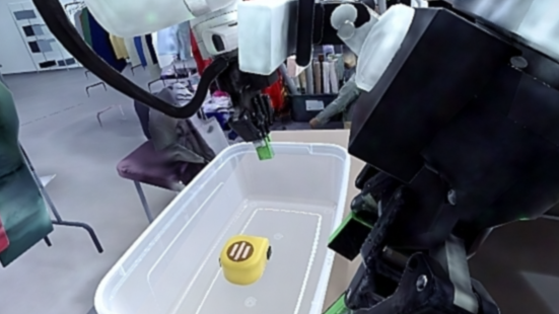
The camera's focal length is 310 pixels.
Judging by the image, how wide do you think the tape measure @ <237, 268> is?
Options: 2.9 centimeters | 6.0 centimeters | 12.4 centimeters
6.0 centimeters
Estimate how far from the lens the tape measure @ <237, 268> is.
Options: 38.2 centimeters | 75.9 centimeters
38.2 centimeters
